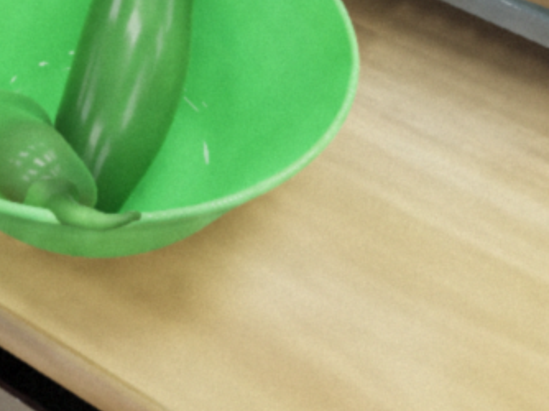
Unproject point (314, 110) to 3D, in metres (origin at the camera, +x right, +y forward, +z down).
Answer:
(0.012, 0.193, -0.030)

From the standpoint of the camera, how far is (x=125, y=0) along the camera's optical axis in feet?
0.659

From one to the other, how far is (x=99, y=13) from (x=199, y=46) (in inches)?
2.28

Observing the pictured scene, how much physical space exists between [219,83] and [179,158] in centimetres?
3.7

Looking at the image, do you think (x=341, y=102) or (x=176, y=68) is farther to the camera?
(x=176, y=68)

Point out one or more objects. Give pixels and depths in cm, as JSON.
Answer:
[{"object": "small green pepper", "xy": [25, 163], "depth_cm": 13.3}]

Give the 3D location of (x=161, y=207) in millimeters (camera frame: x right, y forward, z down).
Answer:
(-42, 222, 1)

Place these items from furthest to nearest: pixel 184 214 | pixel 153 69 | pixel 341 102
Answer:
pixel 153 69 → pixel 341 102 → pixel 184 214

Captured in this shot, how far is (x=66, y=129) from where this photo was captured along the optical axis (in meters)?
0.194

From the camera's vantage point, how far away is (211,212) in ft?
0.480

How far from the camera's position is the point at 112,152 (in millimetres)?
195

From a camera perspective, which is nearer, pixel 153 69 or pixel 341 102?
pixel 341 102

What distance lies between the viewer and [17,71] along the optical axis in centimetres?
23.7

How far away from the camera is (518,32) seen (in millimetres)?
292

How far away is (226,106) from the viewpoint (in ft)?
0.810

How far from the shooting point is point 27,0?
0.231 meters

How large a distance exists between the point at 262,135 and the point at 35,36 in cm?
10.4

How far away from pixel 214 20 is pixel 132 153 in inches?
3.00
